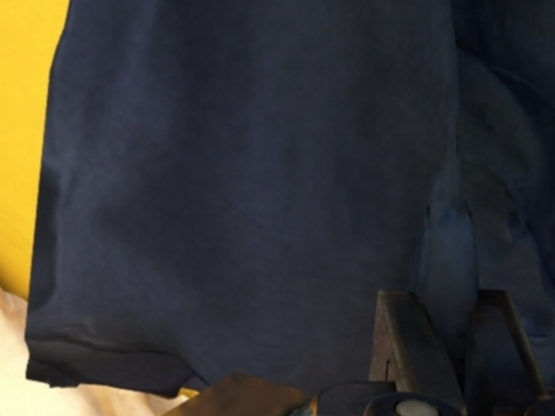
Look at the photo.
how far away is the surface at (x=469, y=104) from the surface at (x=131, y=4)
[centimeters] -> 13.0
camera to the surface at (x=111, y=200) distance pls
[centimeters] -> 21.6
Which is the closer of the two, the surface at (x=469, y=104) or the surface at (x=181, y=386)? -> surface at (x=181, y=386)
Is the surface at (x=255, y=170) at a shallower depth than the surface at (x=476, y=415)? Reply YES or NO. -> NO
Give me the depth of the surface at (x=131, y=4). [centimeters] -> 19.5
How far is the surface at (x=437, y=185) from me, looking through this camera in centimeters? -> 16.5
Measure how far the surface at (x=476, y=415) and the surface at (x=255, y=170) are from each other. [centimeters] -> 6.0
